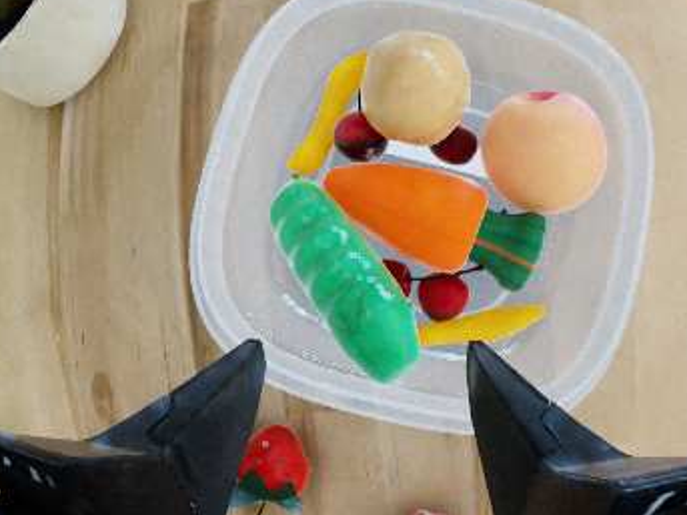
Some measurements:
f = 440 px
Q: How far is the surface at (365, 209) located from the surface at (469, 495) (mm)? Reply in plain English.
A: Somewhere around 151 mm.
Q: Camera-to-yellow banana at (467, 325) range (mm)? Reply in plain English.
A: Estimated at 175 mm.
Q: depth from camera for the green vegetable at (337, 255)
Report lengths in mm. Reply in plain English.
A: 150 mm, roughly.
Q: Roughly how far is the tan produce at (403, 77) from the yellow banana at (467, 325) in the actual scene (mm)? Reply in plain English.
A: Approximately 103 mm.
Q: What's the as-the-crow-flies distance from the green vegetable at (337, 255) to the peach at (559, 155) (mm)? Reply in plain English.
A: The distance is about 86 mm.
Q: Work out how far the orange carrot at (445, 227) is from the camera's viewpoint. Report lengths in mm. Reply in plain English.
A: Looks like 154 mm.
